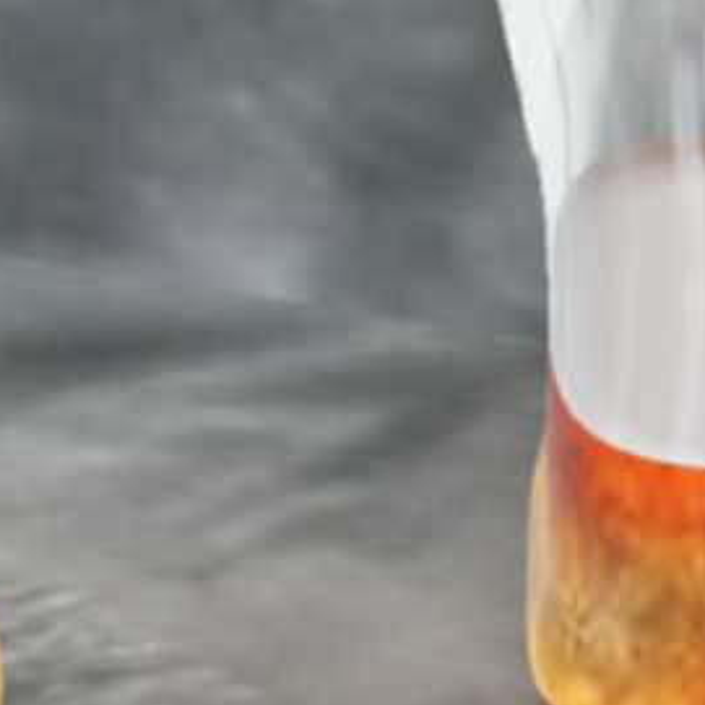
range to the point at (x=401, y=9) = 639 millimeters.
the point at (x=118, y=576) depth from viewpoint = 594 millimeters.
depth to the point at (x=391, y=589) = 589 millimeters.
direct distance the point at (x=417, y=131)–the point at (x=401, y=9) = 13 millimeters.
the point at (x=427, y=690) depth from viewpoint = 568 millimeters.
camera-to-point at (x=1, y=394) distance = 637 millimeters.
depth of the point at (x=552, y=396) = 554 millimeters.
